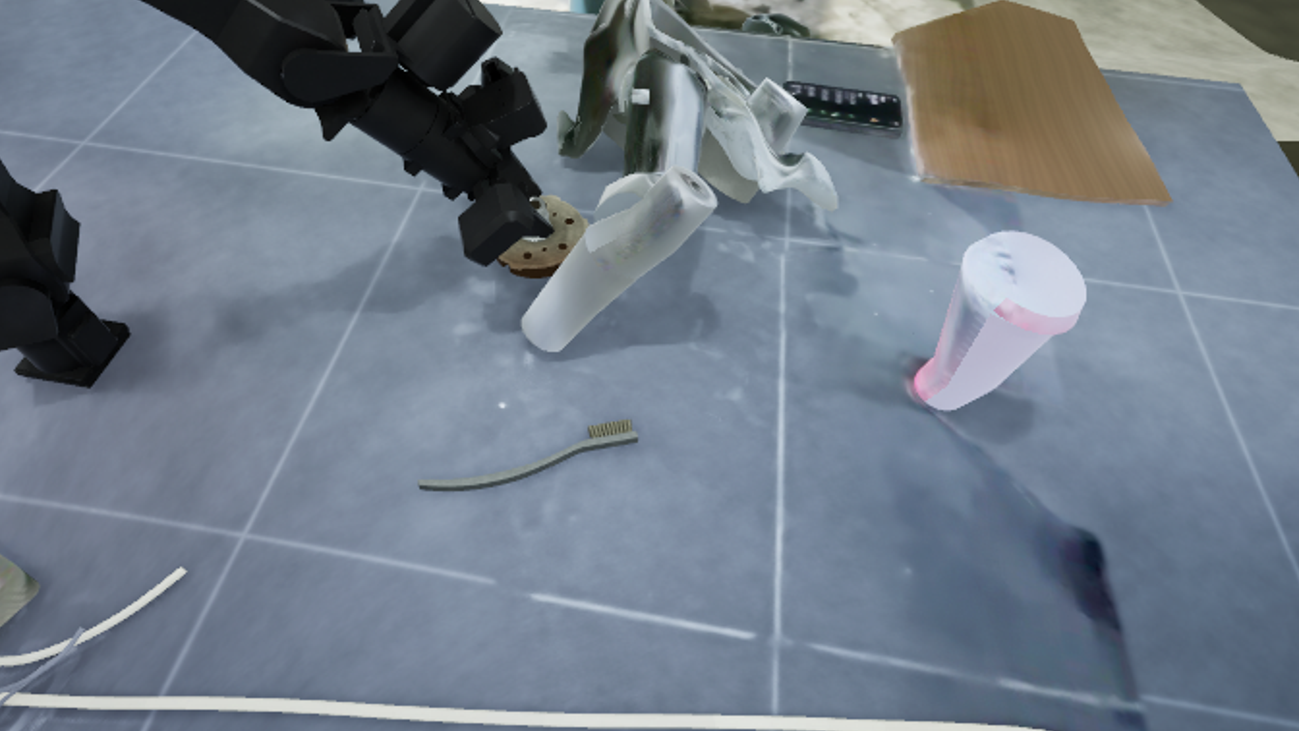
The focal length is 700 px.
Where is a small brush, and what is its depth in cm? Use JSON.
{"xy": [609, 432], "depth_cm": 56.5}
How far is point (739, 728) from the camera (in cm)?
44.1
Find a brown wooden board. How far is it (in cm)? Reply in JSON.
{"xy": [1054, 116], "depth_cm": 84.8}
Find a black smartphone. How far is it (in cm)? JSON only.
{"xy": [868, 120], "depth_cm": 83.3}
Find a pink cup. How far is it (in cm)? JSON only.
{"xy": [973, 358], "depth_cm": 52.1}
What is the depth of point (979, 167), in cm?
78.5
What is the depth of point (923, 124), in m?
0.83
